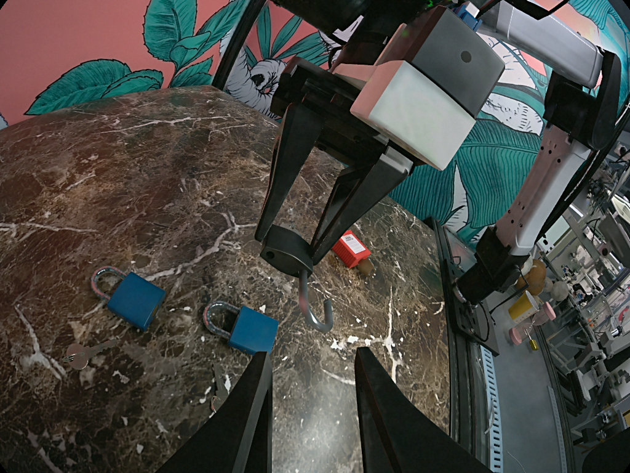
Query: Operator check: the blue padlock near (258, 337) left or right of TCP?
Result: Left
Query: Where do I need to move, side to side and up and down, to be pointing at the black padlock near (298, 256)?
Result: Left: 0.7 cm, up: 0.9 cm
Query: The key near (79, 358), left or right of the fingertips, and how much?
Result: Left: 15.9 cm
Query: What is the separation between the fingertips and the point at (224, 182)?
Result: Around 29.8 cm
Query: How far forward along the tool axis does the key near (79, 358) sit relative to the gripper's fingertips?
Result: Around 0.9 cm
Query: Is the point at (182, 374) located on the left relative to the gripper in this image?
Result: Yes
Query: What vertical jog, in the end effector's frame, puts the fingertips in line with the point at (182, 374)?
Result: Down: 7.3 cm
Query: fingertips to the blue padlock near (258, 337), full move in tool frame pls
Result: Left: 4.2 cm, down: 7.4 cm, forward: 7.7 cm
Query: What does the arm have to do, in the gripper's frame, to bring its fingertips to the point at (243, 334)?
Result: Left: 5.2 cm, down: 6.9 cm, forward: 7.6 cm
